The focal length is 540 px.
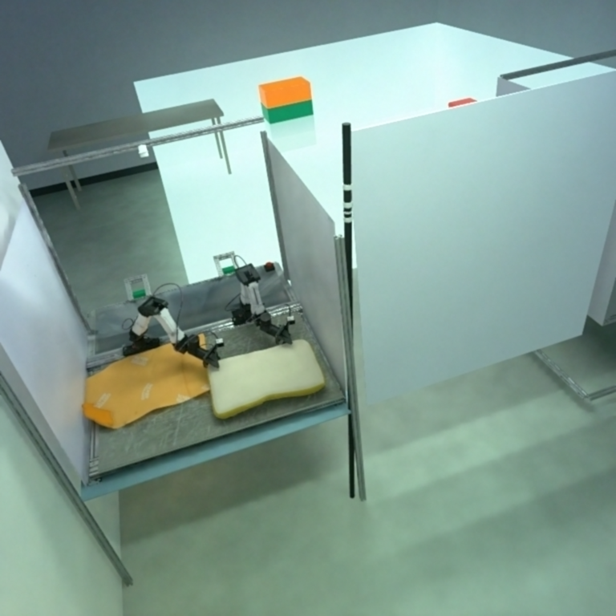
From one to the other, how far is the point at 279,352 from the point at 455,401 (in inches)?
52.96

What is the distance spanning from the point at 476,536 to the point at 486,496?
0.242 m

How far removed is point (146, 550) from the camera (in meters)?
2.792

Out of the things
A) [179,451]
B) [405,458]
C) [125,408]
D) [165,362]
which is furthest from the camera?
[405,458]

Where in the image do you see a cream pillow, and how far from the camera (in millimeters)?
(299, 366), 2514 millimeters

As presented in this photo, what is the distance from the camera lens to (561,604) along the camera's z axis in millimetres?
2361

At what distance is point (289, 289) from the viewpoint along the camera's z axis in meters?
3.195

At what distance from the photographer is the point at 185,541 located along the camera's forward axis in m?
2.810

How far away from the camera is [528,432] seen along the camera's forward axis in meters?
3.104

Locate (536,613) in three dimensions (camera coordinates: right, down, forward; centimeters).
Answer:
(99.8, 133.9, 234.2)

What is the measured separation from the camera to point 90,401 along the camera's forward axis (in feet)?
8.606

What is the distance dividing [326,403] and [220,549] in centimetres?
100.1

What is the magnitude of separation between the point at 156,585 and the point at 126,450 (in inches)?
31.23

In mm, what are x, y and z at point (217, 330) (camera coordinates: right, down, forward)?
(-500, 127, 2965)

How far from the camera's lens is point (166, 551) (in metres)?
2.775

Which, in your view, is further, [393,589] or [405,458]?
[405,458]

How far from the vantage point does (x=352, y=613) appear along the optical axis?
2.429 m
